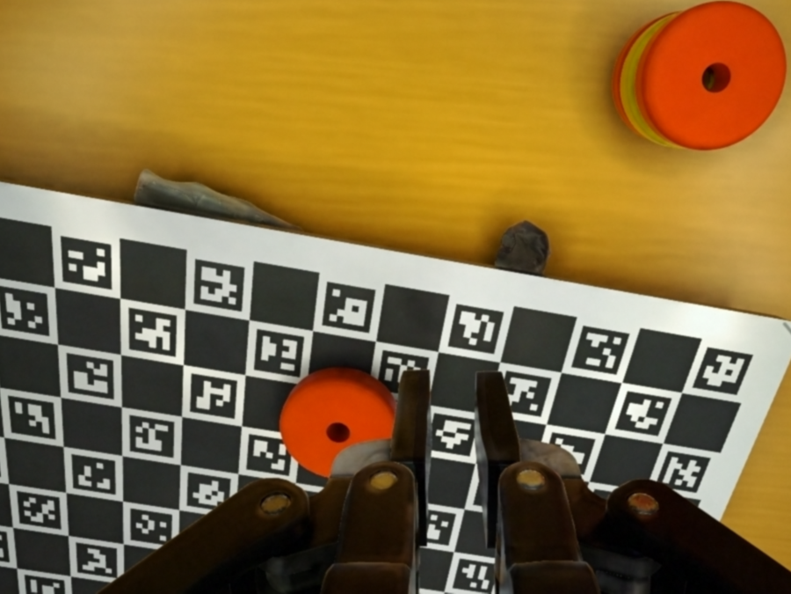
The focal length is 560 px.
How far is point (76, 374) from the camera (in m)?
0.183
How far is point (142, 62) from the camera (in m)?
0.175
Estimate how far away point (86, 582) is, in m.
0.214
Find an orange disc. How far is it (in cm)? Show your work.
Location: (670, 89)
Edges: (635, 75), (785, 75)
Size in the image = 785 - 635 = 150 px
Real size ≈ 3.8 cm
Depth = focal length × real size / size in the image = 560 × 3.8 / 150 = 14.2 cm
